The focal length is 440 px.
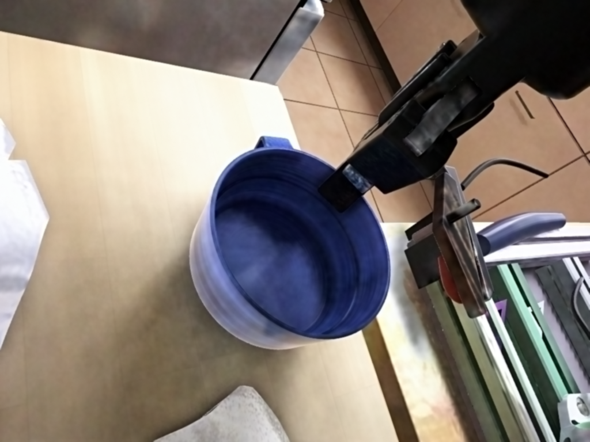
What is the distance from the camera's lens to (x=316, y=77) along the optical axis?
2.07 metres

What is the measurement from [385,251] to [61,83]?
228 millimetres

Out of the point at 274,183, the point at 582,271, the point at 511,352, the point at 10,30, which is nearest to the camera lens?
the point at 274,183

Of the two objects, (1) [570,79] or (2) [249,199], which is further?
(2) [249,199]

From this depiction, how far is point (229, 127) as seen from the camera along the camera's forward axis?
0.34 meters

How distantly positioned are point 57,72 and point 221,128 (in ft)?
0.37

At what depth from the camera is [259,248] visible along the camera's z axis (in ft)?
0.87

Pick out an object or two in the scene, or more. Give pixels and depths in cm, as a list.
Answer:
- blue cup (245, 242): 26.2 cm

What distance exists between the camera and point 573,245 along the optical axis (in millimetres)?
570

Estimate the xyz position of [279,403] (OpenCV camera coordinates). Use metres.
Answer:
(-0.009, 0.106, 0.258)

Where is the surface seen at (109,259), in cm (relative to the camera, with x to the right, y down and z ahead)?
(-10.3, 2.2, 24.5)

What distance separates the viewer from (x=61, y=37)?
52.9 cm

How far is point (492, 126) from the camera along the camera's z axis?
72.91 inches

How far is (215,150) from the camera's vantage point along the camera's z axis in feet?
1.06

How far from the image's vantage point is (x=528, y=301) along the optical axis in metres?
0.45

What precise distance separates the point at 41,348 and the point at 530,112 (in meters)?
1.87

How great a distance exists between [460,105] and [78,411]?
0.708ft

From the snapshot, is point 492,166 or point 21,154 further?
point 492,166
